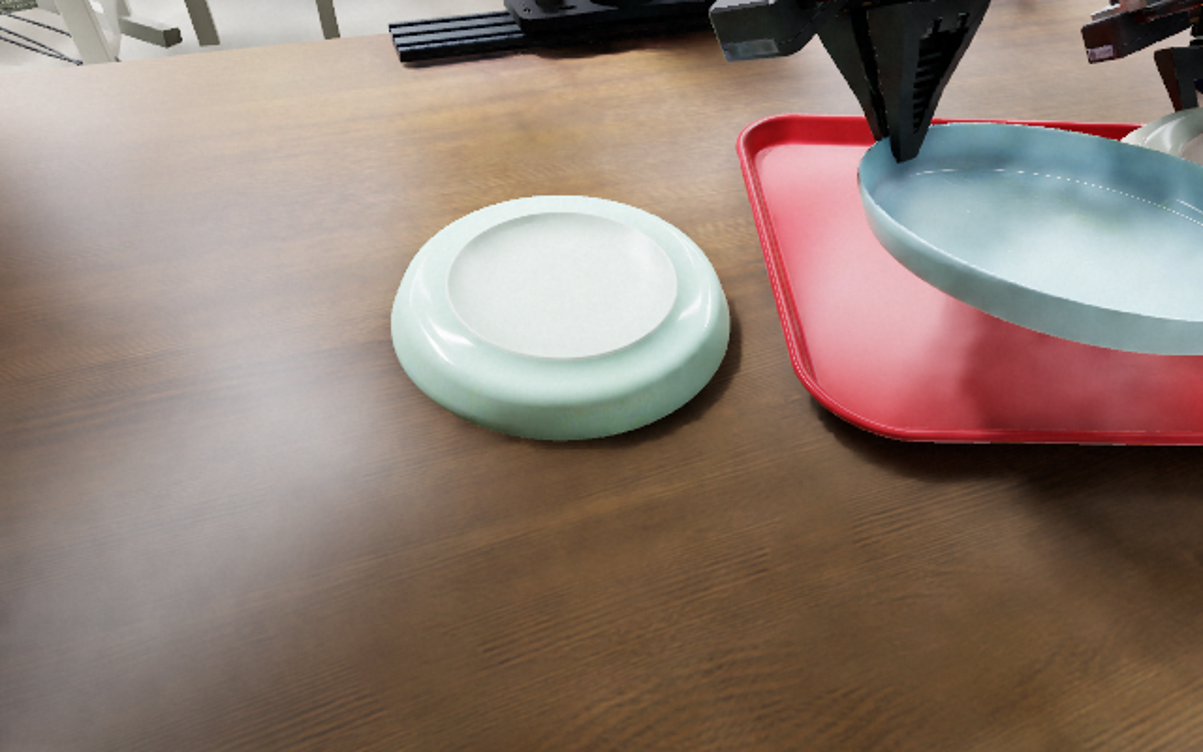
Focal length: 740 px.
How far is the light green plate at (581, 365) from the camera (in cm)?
37.9
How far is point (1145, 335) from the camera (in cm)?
25.0
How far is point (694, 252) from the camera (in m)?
0.413
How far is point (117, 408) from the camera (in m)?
0.351
